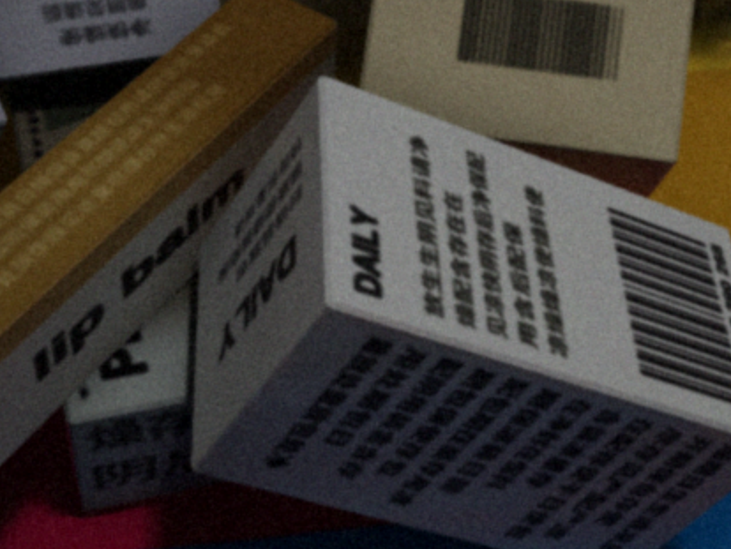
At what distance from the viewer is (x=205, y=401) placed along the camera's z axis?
207 mm

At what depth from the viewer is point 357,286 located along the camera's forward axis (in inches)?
7.20

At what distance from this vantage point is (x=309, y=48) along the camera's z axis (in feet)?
0.76

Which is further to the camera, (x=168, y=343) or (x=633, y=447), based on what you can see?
(x=168, y=343)

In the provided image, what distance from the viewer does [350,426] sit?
0.648 ft

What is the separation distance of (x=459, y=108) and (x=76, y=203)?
59 mm

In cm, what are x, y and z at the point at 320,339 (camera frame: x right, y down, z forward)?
(-0.5, 0.8, 18.4)

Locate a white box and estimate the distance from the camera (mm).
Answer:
(590, 362), 196 mm

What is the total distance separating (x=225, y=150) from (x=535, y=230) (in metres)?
0.05

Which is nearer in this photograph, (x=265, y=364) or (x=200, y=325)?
(x=265, y=364)

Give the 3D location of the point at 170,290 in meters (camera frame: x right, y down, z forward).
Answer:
(-0.029, 0.002, 0.230)

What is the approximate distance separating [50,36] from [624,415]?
0.371ft

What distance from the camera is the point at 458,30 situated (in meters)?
0.23

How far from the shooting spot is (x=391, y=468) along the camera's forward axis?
0.20 metres

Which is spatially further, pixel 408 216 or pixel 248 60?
pixel 248 60

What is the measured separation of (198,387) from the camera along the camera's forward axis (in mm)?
211

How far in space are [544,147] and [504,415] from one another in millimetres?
50

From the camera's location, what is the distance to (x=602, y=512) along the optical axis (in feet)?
0.71
